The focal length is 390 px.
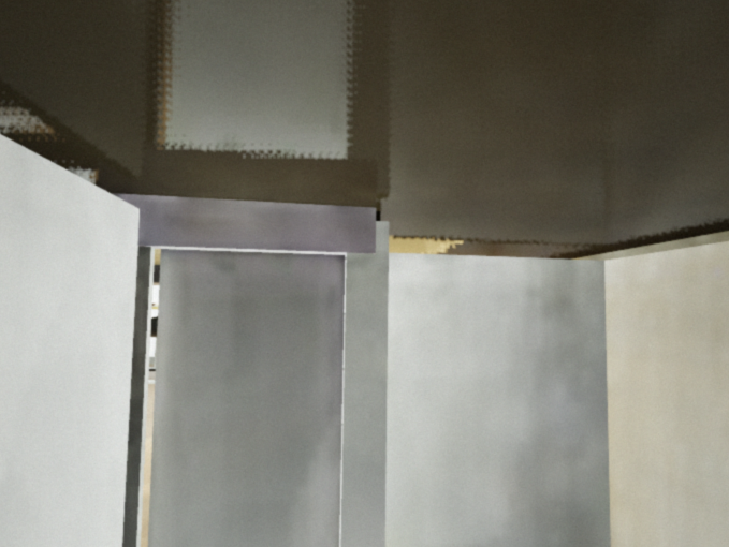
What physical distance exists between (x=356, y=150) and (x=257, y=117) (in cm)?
9.1

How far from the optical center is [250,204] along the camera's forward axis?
1.708 feet

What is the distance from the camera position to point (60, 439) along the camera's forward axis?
0.357m

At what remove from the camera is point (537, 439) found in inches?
33.88

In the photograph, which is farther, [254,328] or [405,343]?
[405,343]

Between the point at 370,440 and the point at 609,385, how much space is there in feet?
2.232

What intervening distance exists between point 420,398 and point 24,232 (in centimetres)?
71.9

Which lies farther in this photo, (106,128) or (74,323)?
(74,323)

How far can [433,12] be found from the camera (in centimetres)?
18.2

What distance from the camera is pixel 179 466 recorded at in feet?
1.686

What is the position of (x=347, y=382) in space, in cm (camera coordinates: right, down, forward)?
(-2.2, 14.6, 51.7)

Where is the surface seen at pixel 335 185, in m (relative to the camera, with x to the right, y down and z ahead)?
(-0.032, -0.100, 0.446)

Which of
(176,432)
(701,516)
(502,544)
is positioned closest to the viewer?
(176,432)

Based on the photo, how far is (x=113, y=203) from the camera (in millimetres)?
441

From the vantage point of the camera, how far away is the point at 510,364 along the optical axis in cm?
86.7

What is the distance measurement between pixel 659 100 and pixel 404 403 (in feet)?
2.344

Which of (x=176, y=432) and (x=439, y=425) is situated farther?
(x=439, y=425)

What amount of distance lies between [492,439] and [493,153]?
0.716 metres

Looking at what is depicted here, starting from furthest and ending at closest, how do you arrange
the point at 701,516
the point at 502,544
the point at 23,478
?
the point at 502,544, the point at 701,516, the point at 23,478

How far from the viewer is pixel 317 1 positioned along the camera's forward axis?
179 millimetres

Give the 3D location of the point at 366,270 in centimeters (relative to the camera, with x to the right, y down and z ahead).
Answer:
(0.4, -0.3, 53.2)

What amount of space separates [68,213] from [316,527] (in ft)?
1.561

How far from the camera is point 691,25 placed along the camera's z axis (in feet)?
0.597
